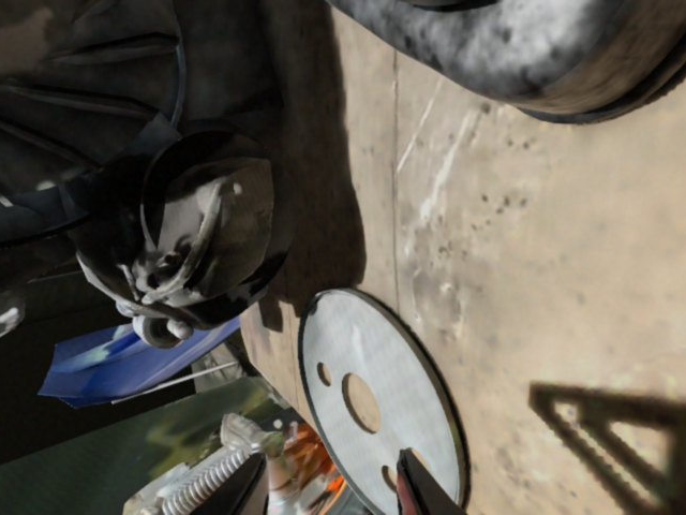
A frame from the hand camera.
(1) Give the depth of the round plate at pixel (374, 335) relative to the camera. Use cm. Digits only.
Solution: 27
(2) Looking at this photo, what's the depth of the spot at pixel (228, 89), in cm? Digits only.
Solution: 29
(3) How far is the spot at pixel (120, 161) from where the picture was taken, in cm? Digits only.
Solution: 23
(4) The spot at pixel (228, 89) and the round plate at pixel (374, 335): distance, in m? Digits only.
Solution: 0.20
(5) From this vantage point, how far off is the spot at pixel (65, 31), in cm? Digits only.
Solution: 19
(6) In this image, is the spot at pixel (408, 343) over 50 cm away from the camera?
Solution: no
